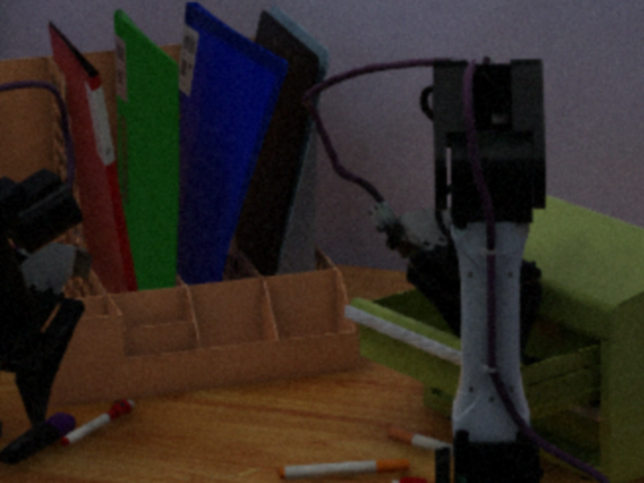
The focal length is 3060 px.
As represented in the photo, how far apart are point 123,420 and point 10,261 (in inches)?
10.64

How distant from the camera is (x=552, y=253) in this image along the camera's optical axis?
2.884m

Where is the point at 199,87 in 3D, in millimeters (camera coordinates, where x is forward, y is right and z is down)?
(3238, -129, -162)

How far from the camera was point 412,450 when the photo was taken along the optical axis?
2.925m

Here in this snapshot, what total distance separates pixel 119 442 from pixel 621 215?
668mm

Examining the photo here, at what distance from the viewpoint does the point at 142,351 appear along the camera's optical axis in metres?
3.090

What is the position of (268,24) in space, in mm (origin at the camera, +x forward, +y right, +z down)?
(3287, -57, -233)

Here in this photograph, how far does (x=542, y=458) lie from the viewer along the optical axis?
289.8 centimetres

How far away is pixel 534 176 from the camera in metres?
2.463

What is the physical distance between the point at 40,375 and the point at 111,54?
534 millimetres

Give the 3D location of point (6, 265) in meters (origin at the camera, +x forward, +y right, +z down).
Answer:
(2.811, -0.288, 0.022)

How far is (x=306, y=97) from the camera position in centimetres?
277.0

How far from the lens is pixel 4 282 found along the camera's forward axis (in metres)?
2.817

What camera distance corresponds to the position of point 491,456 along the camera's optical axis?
8.359 feet

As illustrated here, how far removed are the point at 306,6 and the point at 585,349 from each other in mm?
750

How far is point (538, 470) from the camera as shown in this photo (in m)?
2.565
